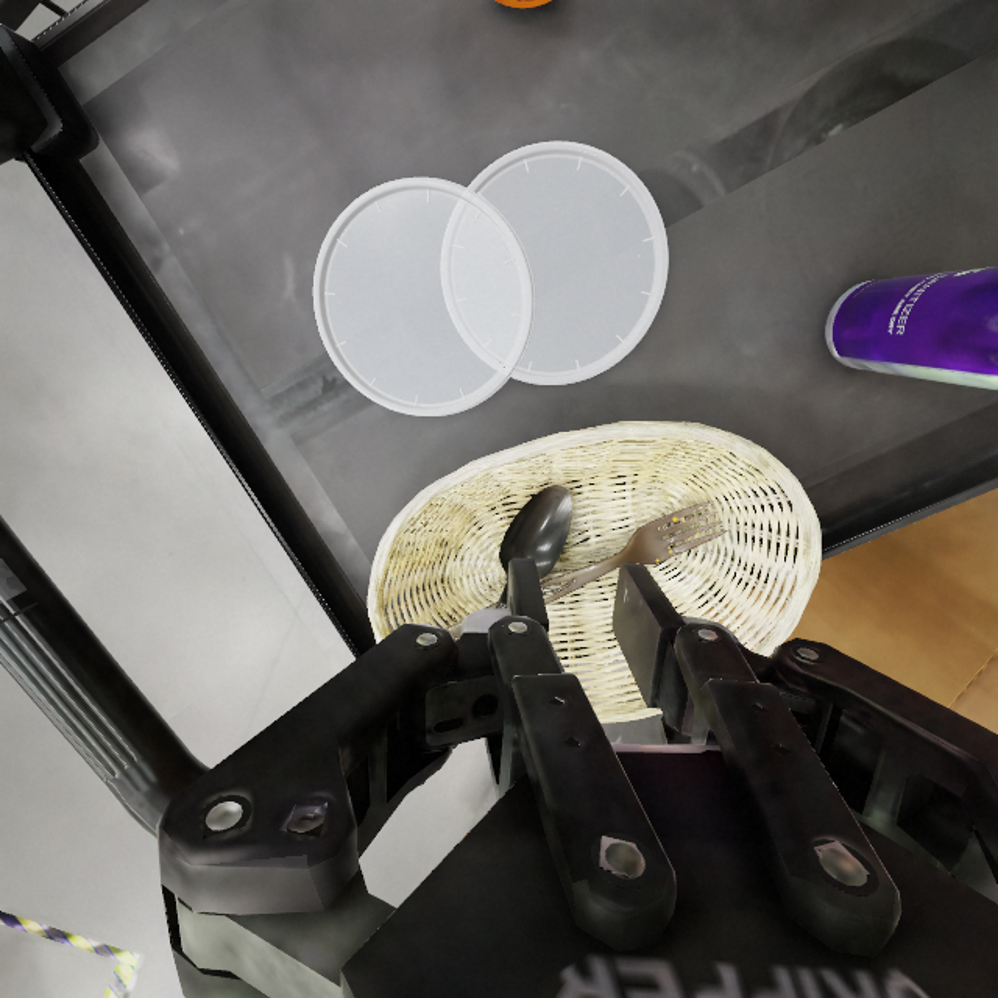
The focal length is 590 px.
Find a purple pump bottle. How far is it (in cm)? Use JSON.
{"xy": [958, 336], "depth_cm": 21.8}
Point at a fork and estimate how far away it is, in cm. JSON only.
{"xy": [651, 546], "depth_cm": 33.8}
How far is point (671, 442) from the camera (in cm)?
29.6
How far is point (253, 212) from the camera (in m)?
0.309
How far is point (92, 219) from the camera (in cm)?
29.8
